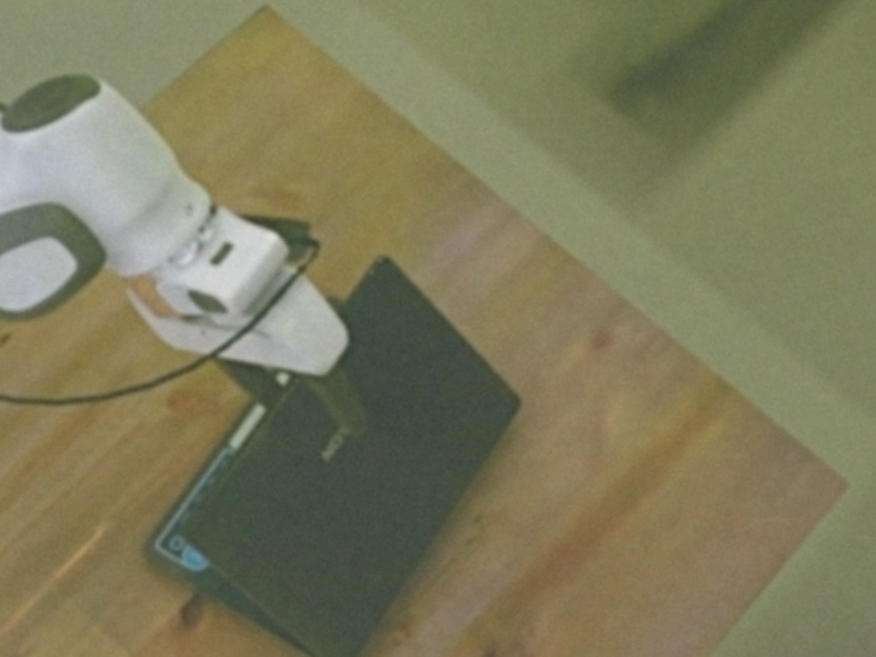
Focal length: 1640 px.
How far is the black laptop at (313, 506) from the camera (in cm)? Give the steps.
Actual span: about 30.6 cm
Endpoints: (241, 615), (442, 313)
Span in the image = sqrt((442 - 241)^2 + (615 - 313)^2) = 363 px
Depth = focal length * actual span / span in the image = 1640 * 30.6 / 363 = 138.2 cm
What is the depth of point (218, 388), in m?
1.473
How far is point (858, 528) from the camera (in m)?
2.299
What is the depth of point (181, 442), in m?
1.450
